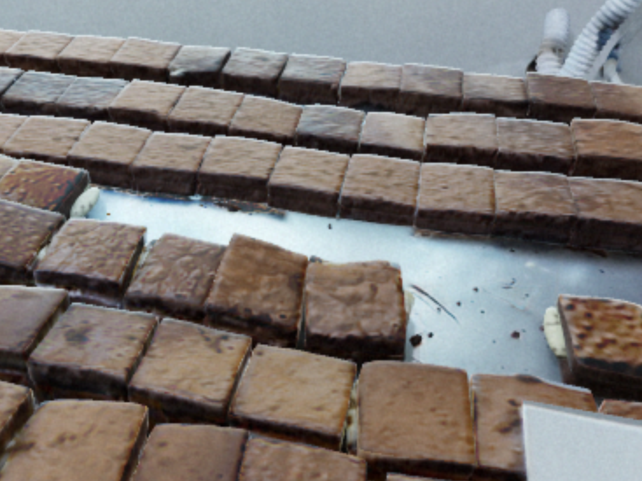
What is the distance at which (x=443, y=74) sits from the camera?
0.68m

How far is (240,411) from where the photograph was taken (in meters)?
0.34

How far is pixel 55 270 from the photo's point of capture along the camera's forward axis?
0.41 meters

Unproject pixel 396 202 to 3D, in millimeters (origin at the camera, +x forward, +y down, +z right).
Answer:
(514, -28, 54)

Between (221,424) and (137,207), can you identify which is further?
(137,207)

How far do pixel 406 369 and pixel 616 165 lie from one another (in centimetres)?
29.5

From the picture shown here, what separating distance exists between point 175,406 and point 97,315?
8.3 centimetres

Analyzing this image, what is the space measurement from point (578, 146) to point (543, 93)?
0.10 m

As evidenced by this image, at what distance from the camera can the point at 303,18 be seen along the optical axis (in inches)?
53.21

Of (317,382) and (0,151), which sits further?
(0,151)

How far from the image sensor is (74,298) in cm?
41.6

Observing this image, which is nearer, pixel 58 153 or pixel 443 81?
pixel 58 153

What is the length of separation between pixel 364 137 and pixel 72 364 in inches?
13.07

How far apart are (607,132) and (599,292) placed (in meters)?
0.17

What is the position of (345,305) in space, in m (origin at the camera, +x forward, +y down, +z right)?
(0.398, 0.038, 0.013)

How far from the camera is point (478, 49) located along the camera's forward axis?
1.36 m

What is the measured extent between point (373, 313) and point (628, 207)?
232 millimetres

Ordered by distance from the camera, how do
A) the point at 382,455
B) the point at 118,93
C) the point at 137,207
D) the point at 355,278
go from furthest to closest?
1. the point at 118,93
2. the point at 137,207
3. the point at 355,278
4. the point at 382,455

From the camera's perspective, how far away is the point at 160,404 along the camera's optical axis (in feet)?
1.12

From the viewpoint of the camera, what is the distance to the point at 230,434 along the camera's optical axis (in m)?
0.32

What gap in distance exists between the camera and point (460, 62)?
1.37 metres

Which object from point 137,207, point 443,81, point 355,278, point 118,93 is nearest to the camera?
point 355,278

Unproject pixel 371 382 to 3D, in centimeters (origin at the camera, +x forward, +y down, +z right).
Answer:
(36.2, 7.5, 2.6)
